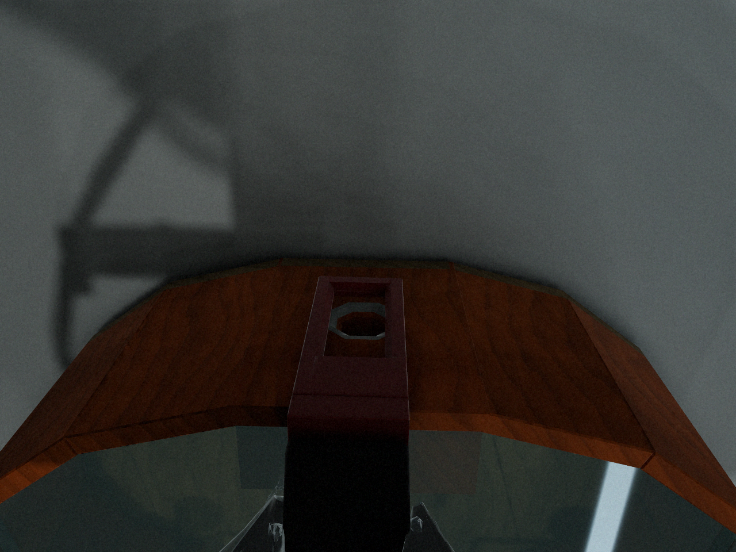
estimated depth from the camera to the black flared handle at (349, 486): 3.3 inches
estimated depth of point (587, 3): 5.2 inches
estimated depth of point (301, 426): 3.3 inches
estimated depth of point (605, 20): 5.2 inches
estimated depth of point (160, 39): 5.4 inches
